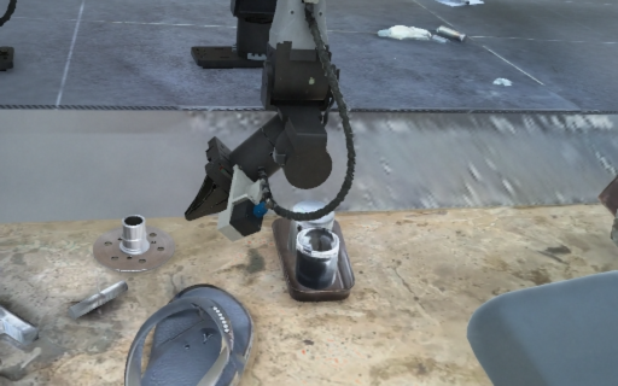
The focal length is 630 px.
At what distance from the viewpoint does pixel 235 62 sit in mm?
993

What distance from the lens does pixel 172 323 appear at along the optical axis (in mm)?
711

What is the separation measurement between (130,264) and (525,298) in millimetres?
488

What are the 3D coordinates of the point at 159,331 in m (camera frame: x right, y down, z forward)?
(-0.166, 0.154, 0.699)

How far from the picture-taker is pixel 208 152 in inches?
31.17

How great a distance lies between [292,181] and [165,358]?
0.238 metres

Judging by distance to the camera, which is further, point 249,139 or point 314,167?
point 249,139

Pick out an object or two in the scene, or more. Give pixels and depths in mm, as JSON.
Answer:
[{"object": "perforated metal disc", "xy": [134, 250], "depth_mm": 824}, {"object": "steel shaft", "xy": [81, 305], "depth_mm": 718}, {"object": "silver forked bracket", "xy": [19, 326], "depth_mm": 675}, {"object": "grey flip flop", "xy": [213, 335], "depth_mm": 701}]

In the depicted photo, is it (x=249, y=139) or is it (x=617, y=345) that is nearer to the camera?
(x=617, y=345)

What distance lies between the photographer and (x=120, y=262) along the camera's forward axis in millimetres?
808

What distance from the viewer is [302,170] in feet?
2.361

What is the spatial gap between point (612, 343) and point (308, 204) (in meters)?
0.422

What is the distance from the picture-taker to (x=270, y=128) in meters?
0.780

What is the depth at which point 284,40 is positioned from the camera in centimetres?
71.5

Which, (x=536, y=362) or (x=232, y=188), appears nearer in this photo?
(x=536, y=362)

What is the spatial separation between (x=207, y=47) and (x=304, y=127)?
1.291ft

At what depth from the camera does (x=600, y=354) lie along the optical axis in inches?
21.84

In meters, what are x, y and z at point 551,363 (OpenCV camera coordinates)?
(0.211, 0.149, 0.548)
